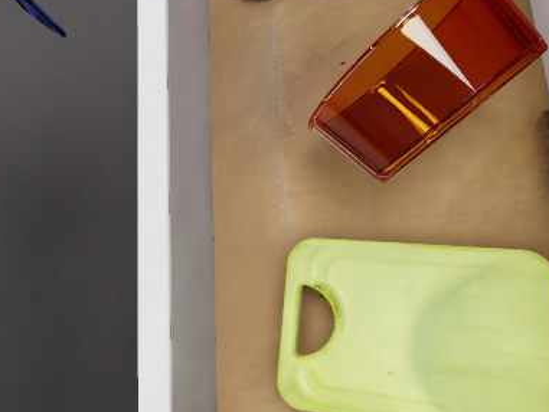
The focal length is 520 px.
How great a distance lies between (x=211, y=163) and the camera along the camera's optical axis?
0.269 metres

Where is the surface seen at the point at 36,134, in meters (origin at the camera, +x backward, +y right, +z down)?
(-1.076, -0.523, -0.159)

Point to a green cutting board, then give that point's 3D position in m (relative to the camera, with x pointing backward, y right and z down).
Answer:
(433,303), at (-0.238, 0.065, 0.042)

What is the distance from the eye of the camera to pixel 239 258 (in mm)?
260

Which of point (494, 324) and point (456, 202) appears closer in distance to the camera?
point (494, 324)

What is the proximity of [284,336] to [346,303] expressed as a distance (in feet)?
0.103

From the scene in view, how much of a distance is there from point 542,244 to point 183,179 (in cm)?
15.6

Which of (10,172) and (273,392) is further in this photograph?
(10,172)

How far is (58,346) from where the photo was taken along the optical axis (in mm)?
966

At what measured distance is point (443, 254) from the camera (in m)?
0.244

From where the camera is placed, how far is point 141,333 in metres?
0.191

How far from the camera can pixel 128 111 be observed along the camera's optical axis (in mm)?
1045

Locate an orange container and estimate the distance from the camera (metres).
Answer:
(391, 127), 0.198 metres

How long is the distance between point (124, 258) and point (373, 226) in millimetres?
803

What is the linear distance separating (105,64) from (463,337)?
101.8 cm

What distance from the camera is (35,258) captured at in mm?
1015

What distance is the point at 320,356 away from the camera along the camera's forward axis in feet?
0.773

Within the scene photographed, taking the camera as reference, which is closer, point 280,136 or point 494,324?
point 494,324

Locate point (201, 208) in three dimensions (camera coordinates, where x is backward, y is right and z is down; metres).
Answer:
(-0.244, -0.036, 0.001)
